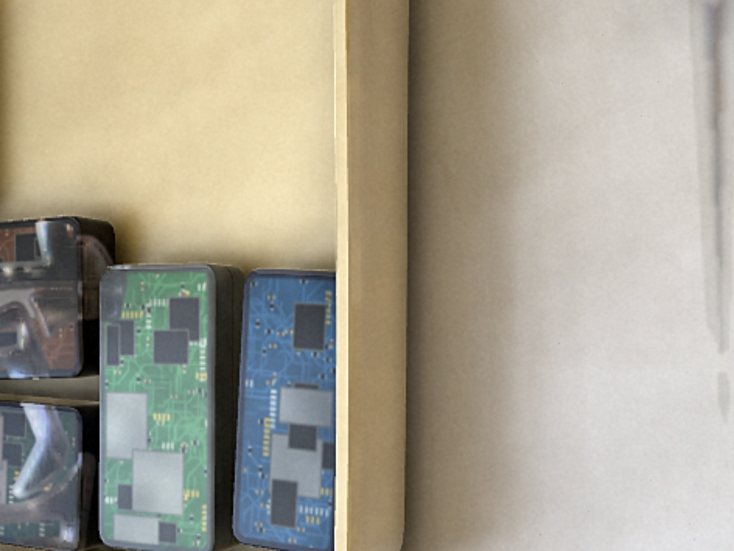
Q1. From the camera, how far is point 5,315?
1. 0.178 metres 2. 0.285 metres 3. 0.737 metres 4. 0.459 metres
A1. 2

Q2. Estimate the distance between the camera and point 122,414.
1. 0.453 metres 2. 0.263 metres
A2. 2

Q3. Answer this for the image: point 279,478 closer to the camera than point 48,25?
1. No 2. Yes
A3. 2

Q4. From where this photo was taken, how far away is point 212,112?
1. 1.030 metres 2. 0.273 metres 3. 2.000 metres 4. 0.530 metres
A4. 2

Q5. What's the distance from my viewpoint to point 361,470?
1. 0.117 metres 2. 0.214 metres
A5. 2

Q6. Estimate the distance that separates point 48,25 and point 361,470.
1. 0.349 metres 2. 0.180 metres
A6. 2

Q7. If I'm looking through this camera, how far away is point 137,207?
1. 0.284 metres 2. 0.634 metres 3. 0.425 metres
A7. 1

